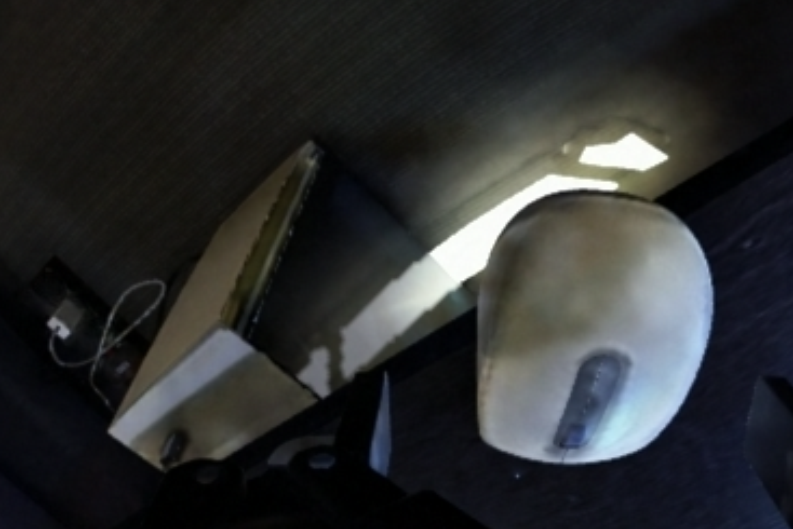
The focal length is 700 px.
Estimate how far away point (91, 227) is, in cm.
100.4
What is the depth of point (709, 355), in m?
0.21
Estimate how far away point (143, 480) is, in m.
1.22
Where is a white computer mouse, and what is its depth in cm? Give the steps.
Position in the image: (627, 359)
Edges: (478, 326), (710, 326)
Size in pixels = 710 − 478 = 232 px
Physical size ≈ 6.0 cm
Distance from the camera = focal length × physical size / size in pixels = 700 × 6.0 / 232 = 18.1 cm
